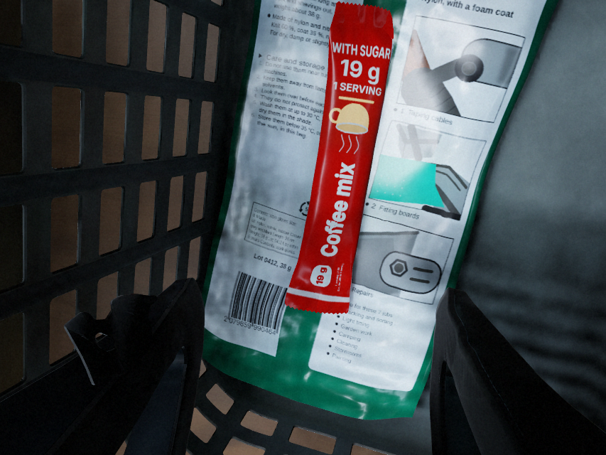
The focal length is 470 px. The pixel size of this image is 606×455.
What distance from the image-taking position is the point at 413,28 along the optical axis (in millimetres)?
220

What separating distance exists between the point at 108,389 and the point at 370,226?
0.648 ft

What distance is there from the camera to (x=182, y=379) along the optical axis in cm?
9.4

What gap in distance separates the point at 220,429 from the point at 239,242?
0.337 ft

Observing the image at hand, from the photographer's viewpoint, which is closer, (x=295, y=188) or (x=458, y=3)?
(x=458, y=3)

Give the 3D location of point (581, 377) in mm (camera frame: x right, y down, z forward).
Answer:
(148, 80, 248)

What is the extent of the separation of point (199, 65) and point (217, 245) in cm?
9.3

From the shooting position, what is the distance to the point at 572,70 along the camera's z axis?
21.8 centimetres

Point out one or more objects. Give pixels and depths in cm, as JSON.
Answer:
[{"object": "stick sachet", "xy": [353, 151], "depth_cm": 23.2}]

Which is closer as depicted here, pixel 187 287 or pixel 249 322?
pixel 187 287

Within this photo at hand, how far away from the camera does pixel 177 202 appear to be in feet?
1.027

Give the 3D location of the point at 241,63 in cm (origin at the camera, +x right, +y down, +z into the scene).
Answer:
(-3.3, -8.8, 25.3)

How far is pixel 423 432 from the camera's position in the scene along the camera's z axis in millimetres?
273

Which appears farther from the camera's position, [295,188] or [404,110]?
[295,188]

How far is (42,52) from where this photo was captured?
13.9 cm

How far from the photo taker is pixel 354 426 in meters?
0.276

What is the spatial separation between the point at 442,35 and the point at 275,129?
9.2cm

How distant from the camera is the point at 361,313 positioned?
0.257 metres
